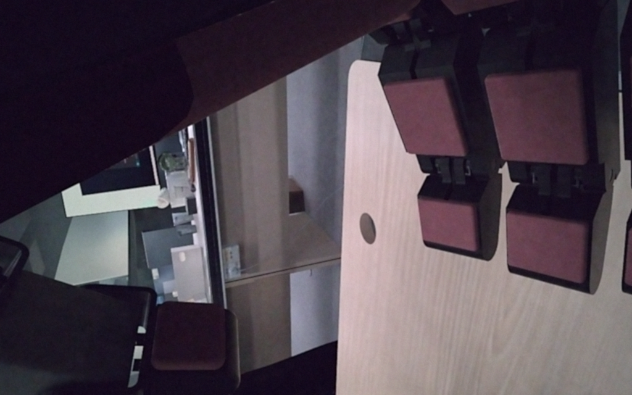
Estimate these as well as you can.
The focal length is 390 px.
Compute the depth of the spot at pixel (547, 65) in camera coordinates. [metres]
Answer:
0.101 metres
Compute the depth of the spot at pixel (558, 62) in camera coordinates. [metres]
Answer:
0.099 metres
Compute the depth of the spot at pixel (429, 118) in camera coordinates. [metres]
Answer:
0.132 metres
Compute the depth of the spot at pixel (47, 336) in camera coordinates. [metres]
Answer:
0.102 metres
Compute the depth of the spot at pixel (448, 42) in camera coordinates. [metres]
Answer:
0.119 metres
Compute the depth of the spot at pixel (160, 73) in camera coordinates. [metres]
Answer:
0.068 metres
